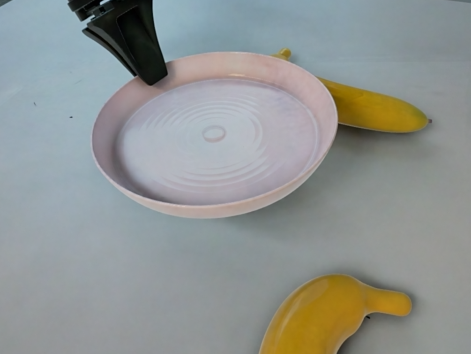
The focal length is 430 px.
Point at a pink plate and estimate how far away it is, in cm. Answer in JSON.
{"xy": [225, 106], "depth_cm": 36.4}
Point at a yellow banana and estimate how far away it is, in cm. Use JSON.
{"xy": [320, 332], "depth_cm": 23.6}
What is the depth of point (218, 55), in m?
0.394
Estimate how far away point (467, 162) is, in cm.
38.3
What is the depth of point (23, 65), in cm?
52.6
